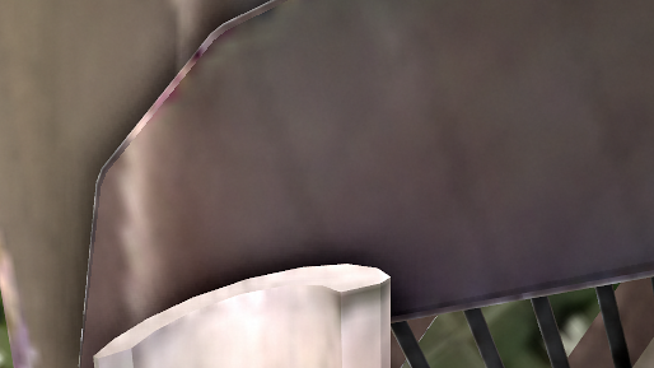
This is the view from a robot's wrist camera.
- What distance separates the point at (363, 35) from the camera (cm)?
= 7.6
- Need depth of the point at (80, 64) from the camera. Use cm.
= 7.9
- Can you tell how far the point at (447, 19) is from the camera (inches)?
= 3.0
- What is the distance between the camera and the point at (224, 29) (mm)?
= 77
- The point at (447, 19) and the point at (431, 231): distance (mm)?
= 16
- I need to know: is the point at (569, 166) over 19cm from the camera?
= Nope.
